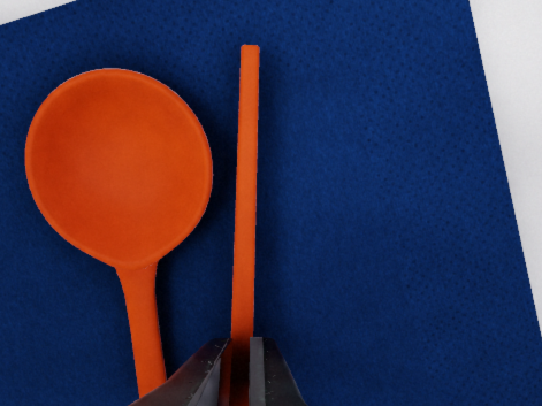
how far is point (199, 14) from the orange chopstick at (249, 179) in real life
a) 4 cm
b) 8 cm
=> a) 4 cm
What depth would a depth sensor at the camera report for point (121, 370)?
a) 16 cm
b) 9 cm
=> a) 16 cm
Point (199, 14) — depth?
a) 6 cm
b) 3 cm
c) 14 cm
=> c) 14 cm
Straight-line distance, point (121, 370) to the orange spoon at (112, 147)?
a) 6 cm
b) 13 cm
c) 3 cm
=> a) 6 cm
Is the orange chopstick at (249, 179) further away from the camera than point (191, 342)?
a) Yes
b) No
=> b) No
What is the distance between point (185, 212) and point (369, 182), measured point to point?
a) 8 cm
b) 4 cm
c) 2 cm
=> b) 4 cm
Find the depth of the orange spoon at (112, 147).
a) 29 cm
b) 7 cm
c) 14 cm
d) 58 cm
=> c) 14 cm
